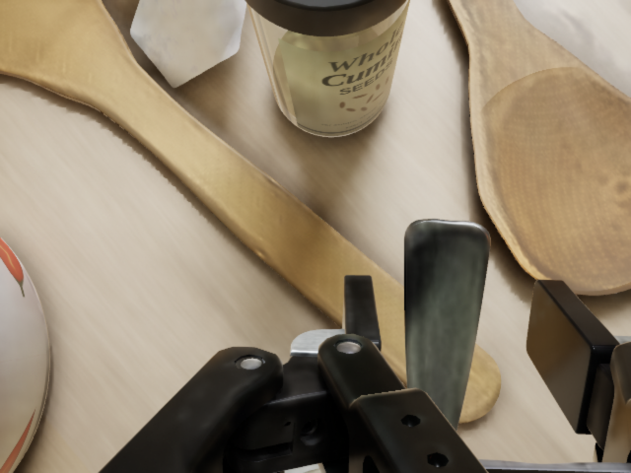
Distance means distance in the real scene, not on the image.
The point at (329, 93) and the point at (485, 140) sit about 7.2 centimeters from each other.
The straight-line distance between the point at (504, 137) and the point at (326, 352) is 14.8 centimeters.
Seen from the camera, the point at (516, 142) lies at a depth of 23.8 centimeters.
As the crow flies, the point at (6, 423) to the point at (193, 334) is 6.8 centimeters.
